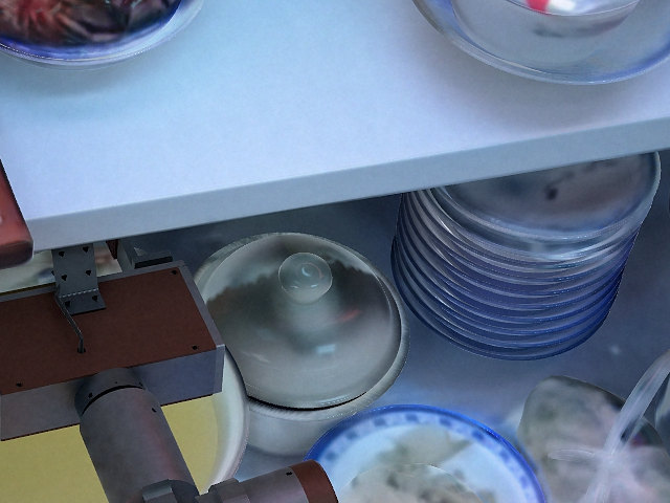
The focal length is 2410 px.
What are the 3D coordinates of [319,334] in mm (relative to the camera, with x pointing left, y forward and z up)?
(10, 1653, -57)

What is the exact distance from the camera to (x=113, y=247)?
1.603 metres

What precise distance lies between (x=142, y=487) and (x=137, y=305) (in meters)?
0.156

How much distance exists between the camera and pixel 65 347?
1.501 metres

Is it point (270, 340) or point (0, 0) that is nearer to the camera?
point (0, 0)

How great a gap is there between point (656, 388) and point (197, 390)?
0.366 meters

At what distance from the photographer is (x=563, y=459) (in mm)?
1694

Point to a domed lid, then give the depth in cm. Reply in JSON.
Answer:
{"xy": [287, 307], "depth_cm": 166.0}

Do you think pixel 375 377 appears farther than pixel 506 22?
Yes

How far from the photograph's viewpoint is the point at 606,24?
154.8 centimetres

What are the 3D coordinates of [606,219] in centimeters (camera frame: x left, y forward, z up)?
(-18.9, 167.7, 2.2)

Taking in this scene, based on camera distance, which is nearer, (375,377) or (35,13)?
(35,13)

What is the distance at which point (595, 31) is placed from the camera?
1550 millimetres

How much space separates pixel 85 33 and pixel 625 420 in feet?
1.580

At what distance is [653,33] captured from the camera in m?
1.625

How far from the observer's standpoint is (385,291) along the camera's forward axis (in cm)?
172.4

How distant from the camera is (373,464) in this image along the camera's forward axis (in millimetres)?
1713
